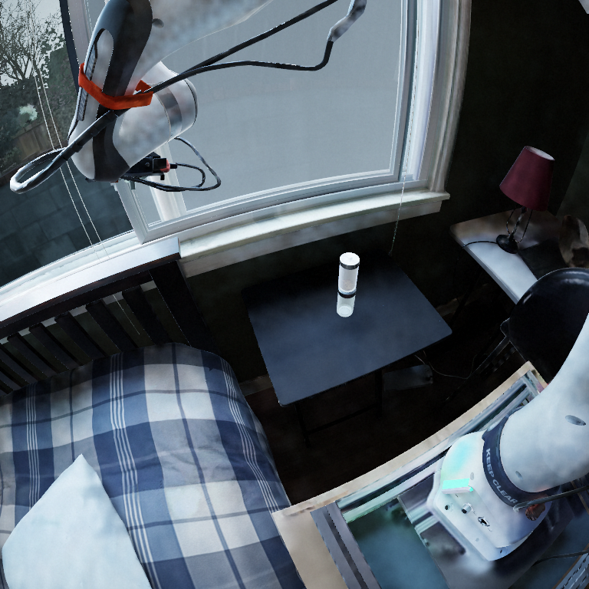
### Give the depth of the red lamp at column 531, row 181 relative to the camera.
61.6 cm

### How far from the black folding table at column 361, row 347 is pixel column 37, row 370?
108.1 cm

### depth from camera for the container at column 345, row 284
65.3 cm

